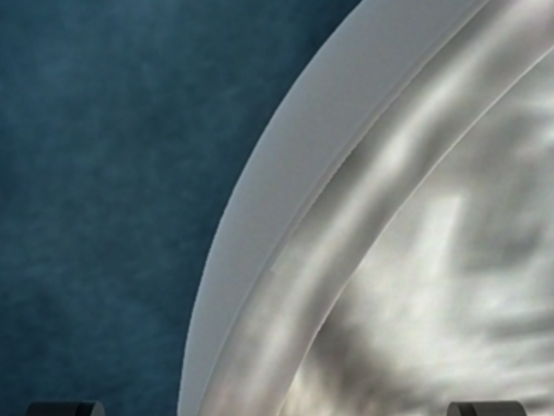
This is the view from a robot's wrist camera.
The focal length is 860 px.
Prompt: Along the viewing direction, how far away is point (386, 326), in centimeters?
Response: 13.0

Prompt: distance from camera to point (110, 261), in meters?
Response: 0.115

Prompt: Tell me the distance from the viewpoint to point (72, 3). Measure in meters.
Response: 0.097

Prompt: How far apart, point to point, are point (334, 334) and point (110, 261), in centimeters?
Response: 3.5

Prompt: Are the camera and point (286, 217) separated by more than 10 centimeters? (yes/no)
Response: no

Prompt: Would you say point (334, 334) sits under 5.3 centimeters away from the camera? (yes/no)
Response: no

